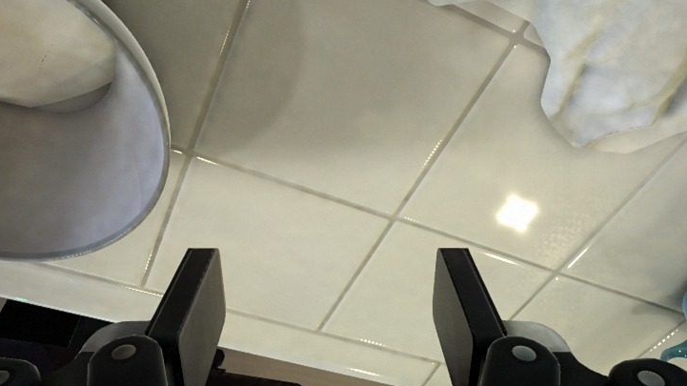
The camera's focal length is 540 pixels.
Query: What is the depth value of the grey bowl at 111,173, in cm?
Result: 22.9 cm
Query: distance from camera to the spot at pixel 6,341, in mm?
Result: 527 mm
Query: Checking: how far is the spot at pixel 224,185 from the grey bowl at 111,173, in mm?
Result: 59 mm
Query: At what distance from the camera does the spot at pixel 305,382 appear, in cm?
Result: 201.7 cm
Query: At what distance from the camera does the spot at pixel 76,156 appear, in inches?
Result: 9.3 in
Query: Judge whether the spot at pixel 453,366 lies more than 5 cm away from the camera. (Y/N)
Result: Y
